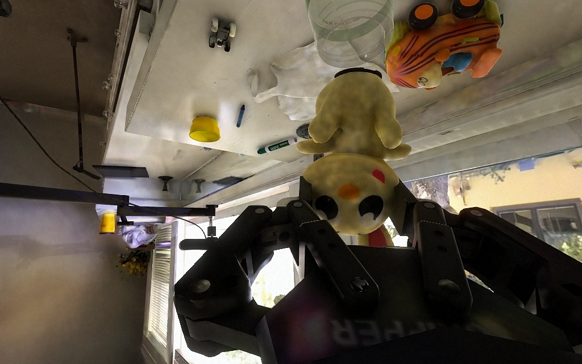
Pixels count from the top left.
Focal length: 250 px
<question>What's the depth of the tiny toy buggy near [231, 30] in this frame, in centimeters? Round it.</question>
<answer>It's 28 cm away.</answer>
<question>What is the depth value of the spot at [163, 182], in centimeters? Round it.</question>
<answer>It's 169 cm away.</answer>
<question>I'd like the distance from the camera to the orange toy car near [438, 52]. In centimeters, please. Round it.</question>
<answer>Roughly 27 cm from the viewpoint.</answer>
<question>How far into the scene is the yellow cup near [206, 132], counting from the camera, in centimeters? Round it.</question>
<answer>The depth is 52 cm.</answer>
